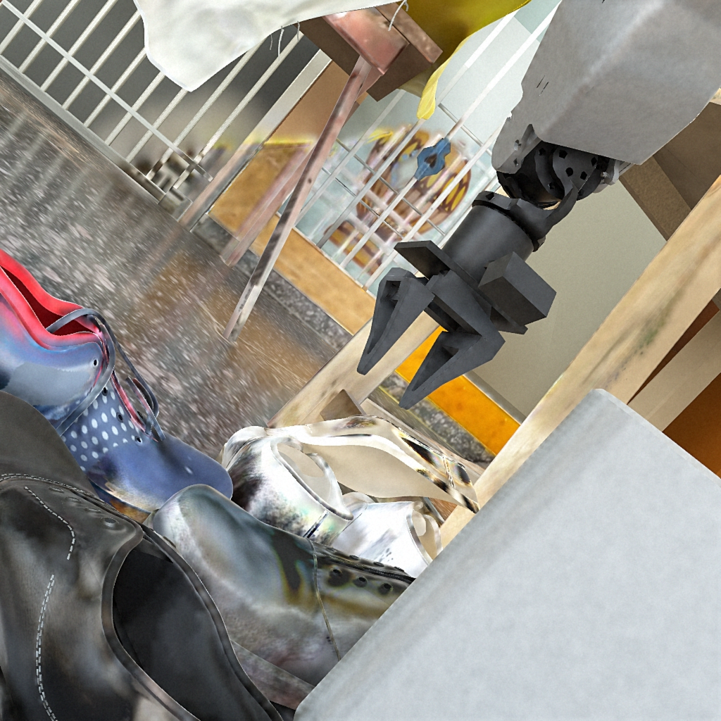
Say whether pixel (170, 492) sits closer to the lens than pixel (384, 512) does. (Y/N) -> Y
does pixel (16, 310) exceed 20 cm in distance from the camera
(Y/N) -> Y
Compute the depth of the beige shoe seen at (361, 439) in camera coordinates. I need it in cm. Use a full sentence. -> In camera coordinates, the beige shoe seen at (361, 439) has a depth of 57.3 cm.
